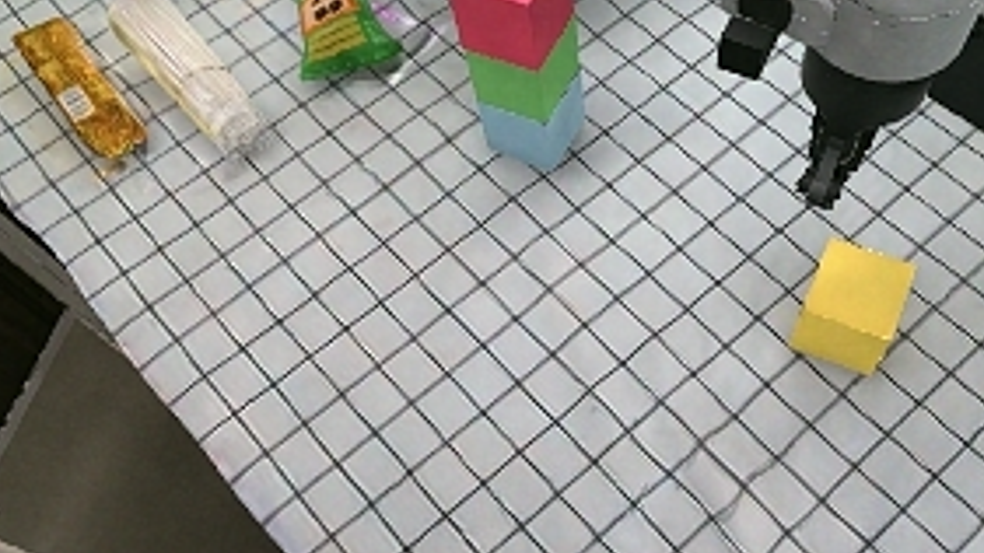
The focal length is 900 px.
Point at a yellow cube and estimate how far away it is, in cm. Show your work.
Pixel: (842, 302)
Opposite edges: (833, 363), (871, 249)
Size in the image = √((871 - 833)² + (363 - 249)²) = 120 px
Physical size ≈ 9.8 cm
Depth = focal length · physical size / size in the image = 900 · 9.8 / 120 = 73.5 cm
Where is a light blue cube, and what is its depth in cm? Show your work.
Pixel: (548, 138)
Opposite edges: (486, 146), (584, 112)
Size in the image = √((584 - 486)² + (146 - 112)²) = 104 px
Physical size ≈ 9.8 cm
Depth = focal length · physical size / size in the image = 900 · 9.8 / 104 = 84.8 cm
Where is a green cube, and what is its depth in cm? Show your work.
Pixel: (492, 89)
Opposite edges: (476, 95), (577, 62)
Size in the image = √((577 - 476)² + (95 - 62)²) = 106 px
Physical size ≈ 9.2 cm
Depth = focal length · physical size / size in the image = 900 · 9.2 / 106 = 78.1 cm
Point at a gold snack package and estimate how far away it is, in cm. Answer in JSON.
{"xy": [68, 85], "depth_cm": 86.7}
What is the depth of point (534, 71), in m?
0.727
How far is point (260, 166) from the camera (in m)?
0.872
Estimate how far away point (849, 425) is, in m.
0.723
